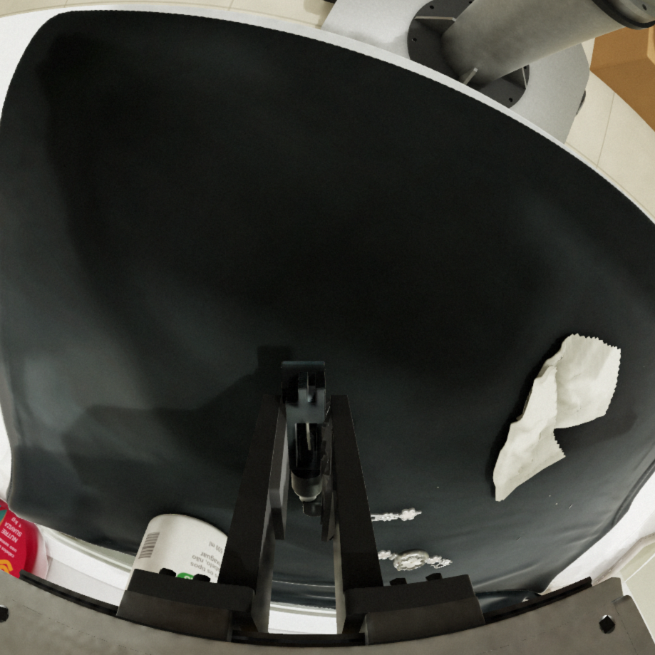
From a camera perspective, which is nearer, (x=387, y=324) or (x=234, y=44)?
(x=234, y=44)

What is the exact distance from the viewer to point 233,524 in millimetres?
76

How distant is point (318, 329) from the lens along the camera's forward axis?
6.19 inches

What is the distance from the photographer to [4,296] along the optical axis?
0.143 metres

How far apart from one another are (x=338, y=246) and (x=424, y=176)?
0.152 ft

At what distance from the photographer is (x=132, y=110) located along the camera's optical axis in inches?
4.47

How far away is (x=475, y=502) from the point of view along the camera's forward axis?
216 millimetres

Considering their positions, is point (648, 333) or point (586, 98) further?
point (586, 98)

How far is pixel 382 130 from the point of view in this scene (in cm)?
12.4

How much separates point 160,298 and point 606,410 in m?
0.287

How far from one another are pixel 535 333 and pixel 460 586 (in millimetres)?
143

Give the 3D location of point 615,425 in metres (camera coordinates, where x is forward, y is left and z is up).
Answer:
(0.198, -0.218, -0.075)

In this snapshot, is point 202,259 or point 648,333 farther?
point 648,333

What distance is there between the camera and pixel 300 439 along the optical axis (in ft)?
0.412

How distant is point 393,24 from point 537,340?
615 millimetres

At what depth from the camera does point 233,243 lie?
0.460 ft

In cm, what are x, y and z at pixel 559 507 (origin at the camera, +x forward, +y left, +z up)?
(23.3, -20.2, -15.7)
